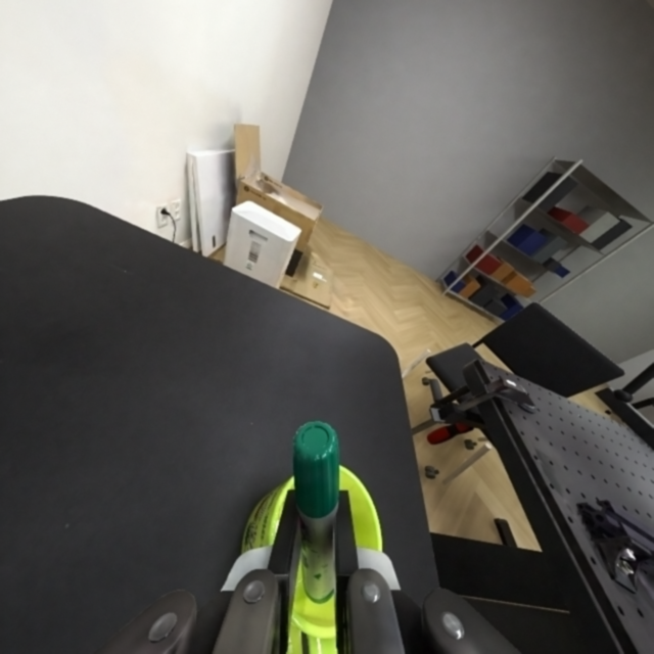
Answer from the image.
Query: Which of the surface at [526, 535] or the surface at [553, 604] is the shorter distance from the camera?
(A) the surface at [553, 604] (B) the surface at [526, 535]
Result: (A) the surface at [553, 604]
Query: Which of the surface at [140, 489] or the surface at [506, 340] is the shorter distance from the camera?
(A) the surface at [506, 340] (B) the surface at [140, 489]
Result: (B) the surface at [140, 489]
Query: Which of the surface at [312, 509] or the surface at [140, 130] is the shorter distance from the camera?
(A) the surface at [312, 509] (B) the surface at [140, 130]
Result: (A) the surface at [312, 509]
